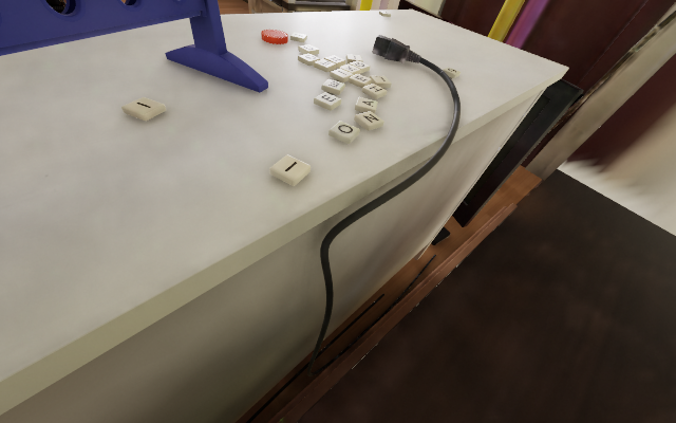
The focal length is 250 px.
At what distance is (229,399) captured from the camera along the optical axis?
32.2 centimetres

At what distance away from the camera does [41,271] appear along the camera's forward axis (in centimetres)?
10.1

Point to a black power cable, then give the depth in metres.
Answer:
(397, 52), 0.322 metres

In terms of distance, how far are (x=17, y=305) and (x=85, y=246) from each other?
27 millimetres

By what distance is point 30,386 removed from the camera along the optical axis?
87mm

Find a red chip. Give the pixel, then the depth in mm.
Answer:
(280, 36), 307 mm

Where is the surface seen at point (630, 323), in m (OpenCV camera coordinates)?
(0.974, 0.372, 0.848)

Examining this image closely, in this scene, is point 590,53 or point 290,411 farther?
point 590,53

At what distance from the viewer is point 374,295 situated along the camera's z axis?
77.6cm

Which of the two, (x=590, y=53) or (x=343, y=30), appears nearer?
(x=343, y=30)

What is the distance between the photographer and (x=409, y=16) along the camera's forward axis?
1.764 feet

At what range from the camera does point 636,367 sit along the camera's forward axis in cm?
75.2

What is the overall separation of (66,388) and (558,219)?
1.520m

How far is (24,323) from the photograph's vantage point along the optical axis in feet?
0.292

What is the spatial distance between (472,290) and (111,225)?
94.2 centimetres

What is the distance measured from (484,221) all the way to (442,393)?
693 millimetres

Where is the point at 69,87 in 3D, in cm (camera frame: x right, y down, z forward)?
(-19.6, -9.1, 18.6)

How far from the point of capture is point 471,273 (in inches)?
34.78

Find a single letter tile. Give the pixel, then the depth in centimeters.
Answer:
[146,111], 17.1 centimeters

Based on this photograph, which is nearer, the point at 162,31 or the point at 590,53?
the point at 162,31
